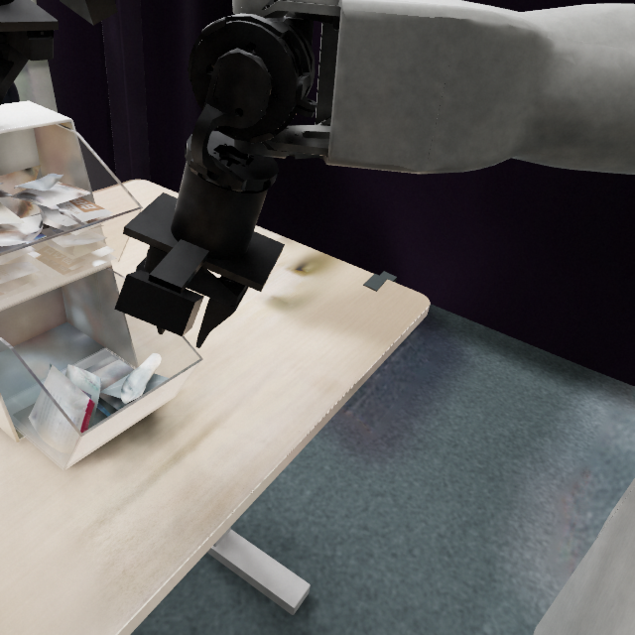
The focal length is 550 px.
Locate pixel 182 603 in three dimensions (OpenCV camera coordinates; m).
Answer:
(-0.271, 0.574, 1.098)

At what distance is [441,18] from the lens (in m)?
0.288

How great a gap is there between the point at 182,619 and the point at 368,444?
0.640m

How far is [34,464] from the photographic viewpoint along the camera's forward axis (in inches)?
18.67

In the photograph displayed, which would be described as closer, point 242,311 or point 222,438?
point 222,438

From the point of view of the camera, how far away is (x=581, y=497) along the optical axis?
4.732 feet

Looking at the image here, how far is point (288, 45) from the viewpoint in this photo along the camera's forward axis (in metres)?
0.308

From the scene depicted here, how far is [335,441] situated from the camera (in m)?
1.503

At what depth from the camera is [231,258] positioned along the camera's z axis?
38.7 centimetres

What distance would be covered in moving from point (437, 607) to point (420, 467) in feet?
1.223

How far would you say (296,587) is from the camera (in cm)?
112.1

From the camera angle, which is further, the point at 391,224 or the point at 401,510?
the point at 391,224

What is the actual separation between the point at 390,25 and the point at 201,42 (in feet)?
0.335

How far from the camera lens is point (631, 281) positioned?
153.2 centimetres

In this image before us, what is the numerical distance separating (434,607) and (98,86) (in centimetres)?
184.3

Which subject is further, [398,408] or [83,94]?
[83,94]

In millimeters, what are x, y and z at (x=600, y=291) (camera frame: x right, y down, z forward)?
(823, -76, 1591)
